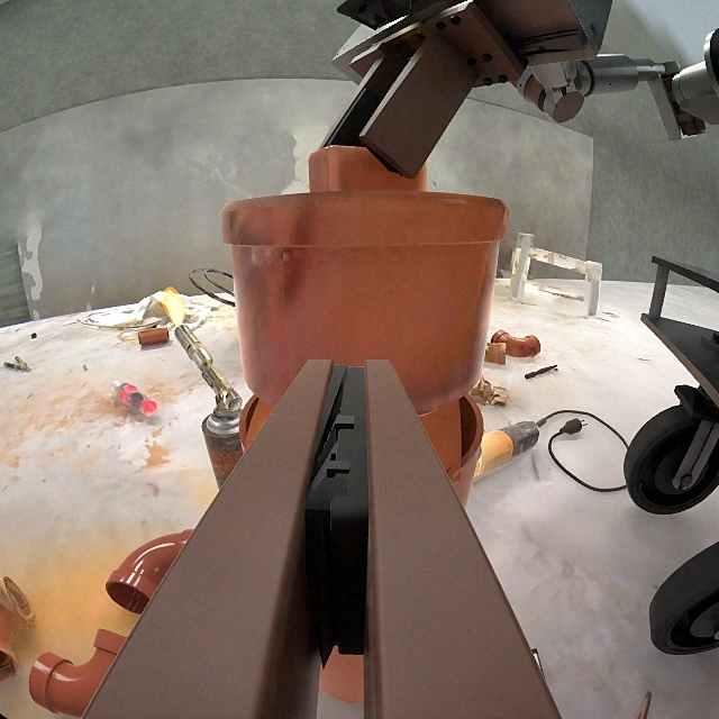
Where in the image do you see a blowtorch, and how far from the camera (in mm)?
(221,427), 385 mm

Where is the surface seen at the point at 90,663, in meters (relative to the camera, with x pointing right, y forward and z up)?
(-0.258, 0.194, -0.292)

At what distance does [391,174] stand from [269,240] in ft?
0.201

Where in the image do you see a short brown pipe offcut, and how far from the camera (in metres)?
[160, 335], 1.068 metres

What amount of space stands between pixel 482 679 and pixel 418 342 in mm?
101

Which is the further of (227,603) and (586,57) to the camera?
(586,57)

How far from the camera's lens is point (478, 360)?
13.5cm

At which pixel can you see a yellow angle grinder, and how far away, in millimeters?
[507,440], 550 millimeters

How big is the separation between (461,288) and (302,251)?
0.049 m

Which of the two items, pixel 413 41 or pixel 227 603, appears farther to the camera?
pixel 413 41

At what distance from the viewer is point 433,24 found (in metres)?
0.097

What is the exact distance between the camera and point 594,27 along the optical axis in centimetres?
7.7

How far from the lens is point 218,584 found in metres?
0.018

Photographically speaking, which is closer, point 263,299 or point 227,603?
point 227,603

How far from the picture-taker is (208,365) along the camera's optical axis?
40.2cm

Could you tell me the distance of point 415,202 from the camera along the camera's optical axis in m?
0.087

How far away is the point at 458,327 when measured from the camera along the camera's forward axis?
0.115 m

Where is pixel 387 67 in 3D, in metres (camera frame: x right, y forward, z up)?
(0.013, 0.131, 0.134)

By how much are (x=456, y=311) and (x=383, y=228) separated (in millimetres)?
38

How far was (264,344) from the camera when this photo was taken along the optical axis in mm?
119
